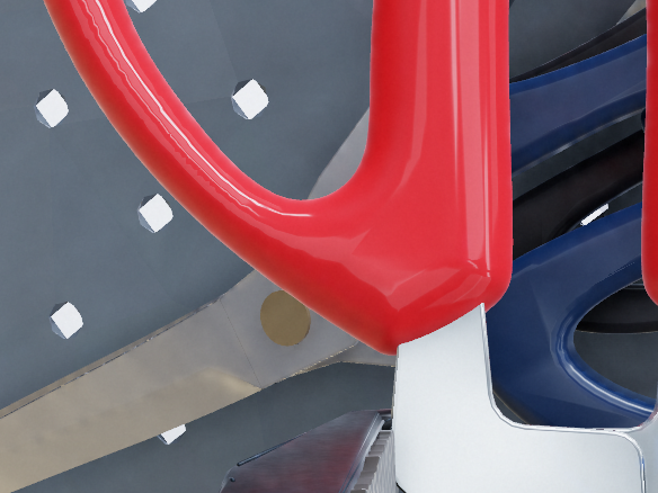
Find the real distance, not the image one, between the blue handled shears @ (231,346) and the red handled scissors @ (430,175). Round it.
~9 centimeters
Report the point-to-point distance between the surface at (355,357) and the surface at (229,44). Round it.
~6 centimeters
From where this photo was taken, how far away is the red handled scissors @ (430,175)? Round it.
~10 centimeters
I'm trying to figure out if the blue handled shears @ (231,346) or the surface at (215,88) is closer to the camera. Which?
the blue handled shears @ (231,346)
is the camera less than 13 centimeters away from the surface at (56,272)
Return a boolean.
false
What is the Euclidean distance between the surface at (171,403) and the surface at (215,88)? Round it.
~6 centimeters
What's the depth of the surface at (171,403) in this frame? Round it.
~19 centimeters
